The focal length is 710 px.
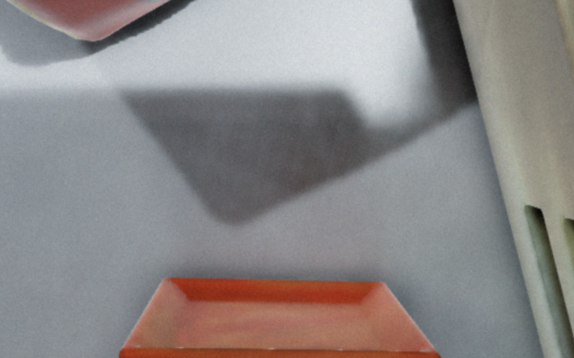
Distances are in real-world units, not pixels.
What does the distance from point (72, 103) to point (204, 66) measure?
0.03m

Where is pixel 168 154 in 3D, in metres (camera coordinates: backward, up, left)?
(-0.165, 0.006, 0.028)

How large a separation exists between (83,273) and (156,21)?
0.06m

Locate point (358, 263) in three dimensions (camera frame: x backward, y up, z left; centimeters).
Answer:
(-16.8, -2.0, -1.7)

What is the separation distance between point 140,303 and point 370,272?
56 millimetres

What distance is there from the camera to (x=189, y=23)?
163 millimetres

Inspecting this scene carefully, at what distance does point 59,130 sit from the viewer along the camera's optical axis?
0.538 ft

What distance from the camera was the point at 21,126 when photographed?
0.16m

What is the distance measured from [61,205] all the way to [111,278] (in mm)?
21

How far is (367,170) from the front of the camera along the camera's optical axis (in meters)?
0.17

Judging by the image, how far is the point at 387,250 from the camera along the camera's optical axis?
168 mm

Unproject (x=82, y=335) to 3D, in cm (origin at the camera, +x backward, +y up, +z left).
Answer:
(-16.8, -3.8, 4.9)

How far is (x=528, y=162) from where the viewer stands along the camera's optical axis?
0.14 meters

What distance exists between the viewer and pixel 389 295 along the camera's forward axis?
0.506ft

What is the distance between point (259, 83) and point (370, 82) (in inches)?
1.01

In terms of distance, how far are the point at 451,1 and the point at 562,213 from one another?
0.191 ft

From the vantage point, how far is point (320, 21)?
163mm

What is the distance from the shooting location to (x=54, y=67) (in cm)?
16.3
